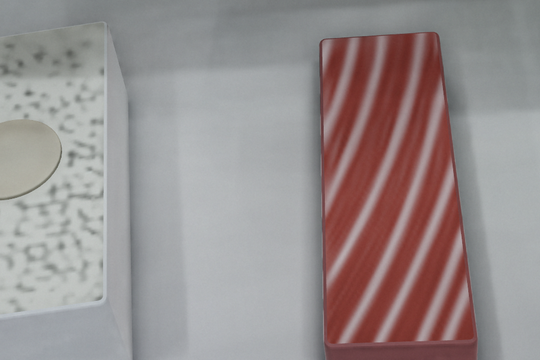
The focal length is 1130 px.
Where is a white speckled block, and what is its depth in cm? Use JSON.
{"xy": [15, 226], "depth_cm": 19.7}
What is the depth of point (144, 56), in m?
0.258
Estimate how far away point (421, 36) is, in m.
0.235
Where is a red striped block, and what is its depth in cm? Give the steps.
Location: (396, 219)
Endpoints: (321, 197), (459, 195)
Size in the image = √((459 − 321)² + (197 − 195)²) = 138 px
Physical size ≈ 2.5 cm
Depth = focal length × physical size / size in the image = 1130 × 2.5 / 138 = 20.5 cm
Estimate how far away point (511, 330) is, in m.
0.194
